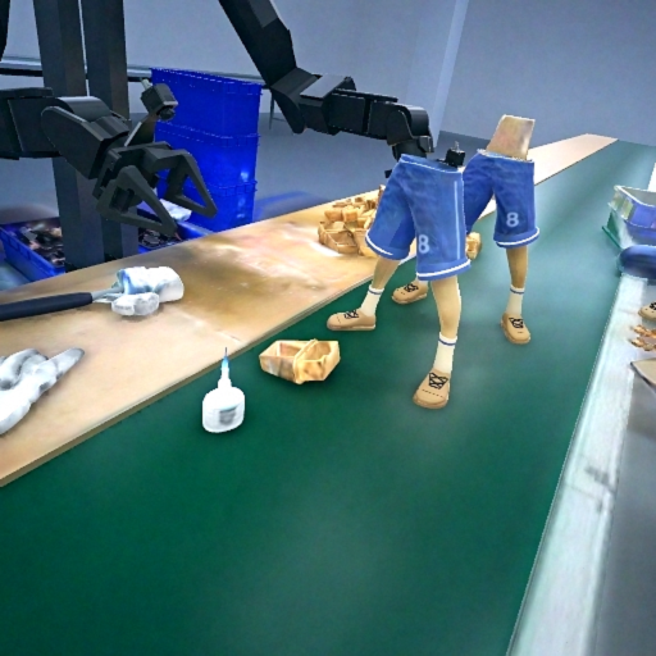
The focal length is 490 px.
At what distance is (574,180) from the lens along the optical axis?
2361 millimetres

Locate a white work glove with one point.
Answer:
(24, 372)

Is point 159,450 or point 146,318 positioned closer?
point 159,450

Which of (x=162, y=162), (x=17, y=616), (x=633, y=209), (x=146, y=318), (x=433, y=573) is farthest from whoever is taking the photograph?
(x=633, y=209)

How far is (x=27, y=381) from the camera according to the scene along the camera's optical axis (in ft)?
1.612

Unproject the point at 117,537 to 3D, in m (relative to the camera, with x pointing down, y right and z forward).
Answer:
(0.164, -0.165, 0.385)

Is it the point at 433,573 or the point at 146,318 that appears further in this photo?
the point at 146,318

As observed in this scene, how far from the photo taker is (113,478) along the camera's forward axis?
435mm

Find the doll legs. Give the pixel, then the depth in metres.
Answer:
[419,181], 0.540 metres

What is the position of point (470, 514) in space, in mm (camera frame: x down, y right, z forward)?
(172, 132, 452)

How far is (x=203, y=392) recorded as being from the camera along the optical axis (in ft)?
1.829

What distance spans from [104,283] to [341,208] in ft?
2.108

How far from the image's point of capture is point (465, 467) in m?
0.507

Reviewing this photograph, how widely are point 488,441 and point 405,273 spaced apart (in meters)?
0.484

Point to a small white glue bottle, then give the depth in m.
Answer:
(221, 418), 0.493 m

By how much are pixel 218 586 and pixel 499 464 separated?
1.008 feet

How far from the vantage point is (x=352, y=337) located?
0.715m

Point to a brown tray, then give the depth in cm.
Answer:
(295, 363), 57.8 cm

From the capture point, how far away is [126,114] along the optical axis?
102.1 cm

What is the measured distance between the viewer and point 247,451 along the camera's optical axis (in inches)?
19.10

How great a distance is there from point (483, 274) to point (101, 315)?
732mm
